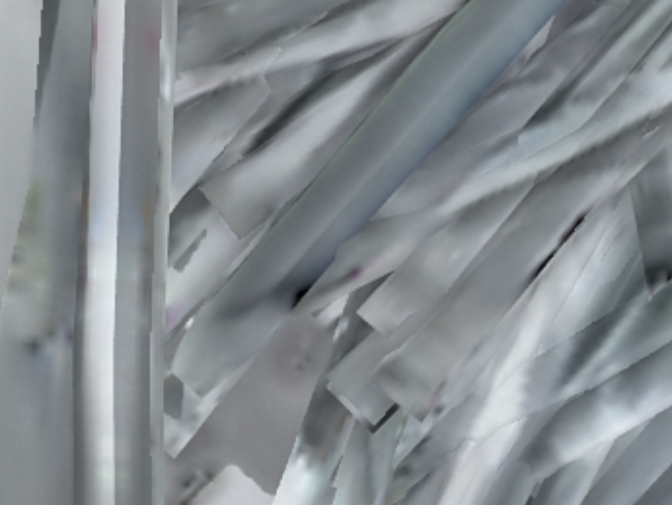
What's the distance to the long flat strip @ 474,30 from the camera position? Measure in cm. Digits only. 35.9
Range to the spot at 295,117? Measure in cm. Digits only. 36.9
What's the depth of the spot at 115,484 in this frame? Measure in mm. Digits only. 137
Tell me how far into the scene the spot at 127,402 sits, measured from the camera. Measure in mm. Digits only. 141
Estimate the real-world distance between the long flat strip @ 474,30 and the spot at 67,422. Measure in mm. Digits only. 251
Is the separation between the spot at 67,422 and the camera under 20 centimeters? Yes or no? Yes
